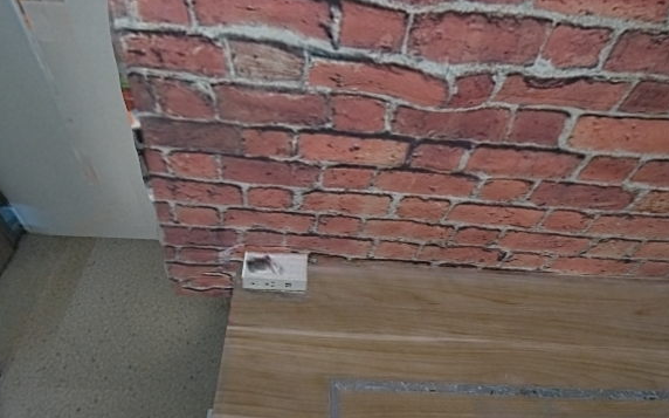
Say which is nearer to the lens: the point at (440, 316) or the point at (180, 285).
point at (440, 316)
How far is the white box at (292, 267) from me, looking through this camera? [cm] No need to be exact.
92
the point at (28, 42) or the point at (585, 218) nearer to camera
point at (585, 218)
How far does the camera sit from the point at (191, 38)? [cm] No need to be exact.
64
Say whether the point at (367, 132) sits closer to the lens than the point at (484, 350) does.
Yes
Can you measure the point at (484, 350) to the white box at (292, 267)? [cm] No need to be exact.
42
